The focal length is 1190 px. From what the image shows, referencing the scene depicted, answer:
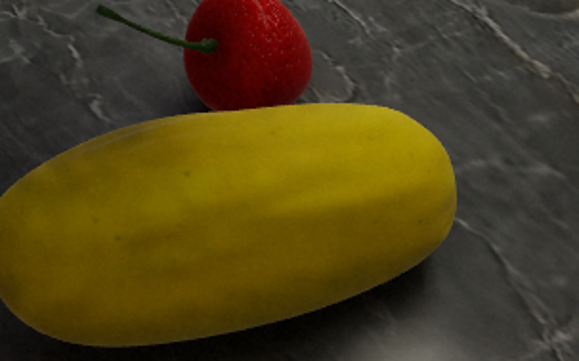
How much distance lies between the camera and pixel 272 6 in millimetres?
351

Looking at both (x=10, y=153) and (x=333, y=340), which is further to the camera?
(x=10, y=153)

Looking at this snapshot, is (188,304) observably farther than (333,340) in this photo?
No

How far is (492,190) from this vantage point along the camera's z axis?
1.156 ft

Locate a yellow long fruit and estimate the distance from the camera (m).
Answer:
(186,232), 0.264 m

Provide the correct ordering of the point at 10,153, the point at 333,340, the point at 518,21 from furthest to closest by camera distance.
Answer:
the point at 518,21, the point at 10,153, the point at 333,340

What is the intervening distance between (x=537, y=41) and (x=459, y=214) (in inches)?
3.70

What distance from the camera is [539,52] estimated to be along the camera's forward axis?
0.405m

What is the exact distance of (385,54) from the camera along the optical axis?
40.0 centimetres

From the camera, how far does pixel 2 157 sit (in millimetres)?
350

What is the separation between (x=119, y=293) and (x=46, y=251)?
0.019 meters

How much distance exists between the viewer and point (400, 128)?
29.7 cm

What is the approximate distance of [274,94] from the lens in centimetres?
35.2

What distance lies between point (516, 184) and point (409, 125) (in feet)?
0.214

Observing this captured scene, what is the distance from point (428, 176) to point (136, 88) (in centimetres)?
12.1

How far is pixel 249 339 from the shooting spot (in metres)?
0.303

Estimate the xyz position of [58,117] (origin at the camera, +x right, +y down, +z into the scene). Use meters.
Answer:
(-0.072, -0.020, 0.366)

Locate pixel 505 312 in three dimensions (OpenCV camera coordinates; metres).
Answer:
(0.056, 0.034, 0.316)
